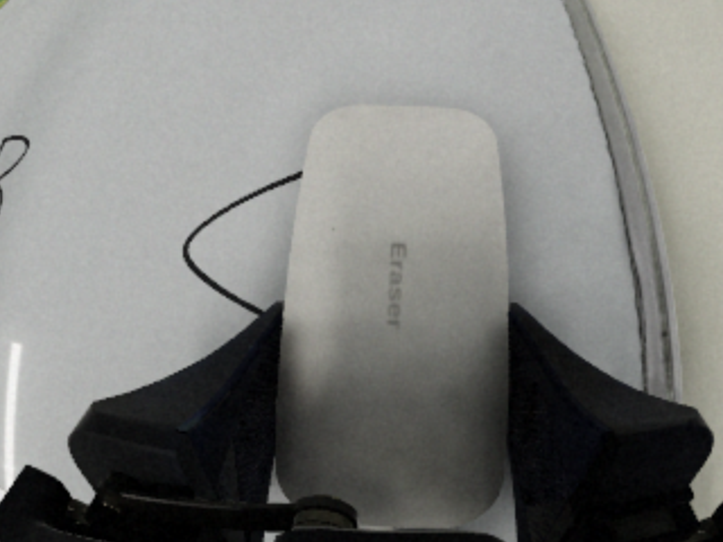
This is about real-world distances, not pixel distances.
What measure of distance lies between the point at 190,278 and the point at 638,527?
15.2cm

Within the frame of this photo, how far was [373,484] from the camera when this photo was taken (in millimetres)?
99

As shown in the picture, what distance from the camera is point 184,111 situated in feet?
0.568

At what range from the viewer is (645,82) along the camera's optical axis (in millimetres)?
175

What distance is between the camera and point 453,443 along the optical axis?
0.098 meters

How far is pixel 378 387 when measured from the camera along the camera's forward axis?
0.102 metres

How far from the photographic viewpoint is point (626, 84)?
0.175m

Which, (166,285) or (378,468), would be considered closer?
(378,468)

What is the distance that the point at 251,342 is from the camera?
9.5cm

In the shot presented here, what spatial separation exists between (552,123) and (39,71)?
0.309m

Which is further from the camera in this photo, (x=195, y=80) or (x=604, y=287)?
(x=195, y=80)

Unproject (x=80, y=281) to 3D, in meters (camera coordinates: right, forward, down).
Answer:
(-0.121, 0.154, 0.007)

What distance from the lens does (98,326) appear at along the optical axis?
0.483 ft

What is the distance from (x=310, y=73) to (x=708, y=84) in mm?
232

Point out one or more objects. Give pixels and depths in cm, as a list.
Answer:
- white eraser (432, 378): 10.1 cm

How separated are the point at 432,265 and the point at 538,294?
0.171 ft

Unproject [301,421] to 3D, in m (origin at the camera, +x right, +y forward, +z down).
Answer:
(-0.016, 0.103, 0.039)

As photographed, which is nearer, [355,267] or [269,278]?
[355,267]
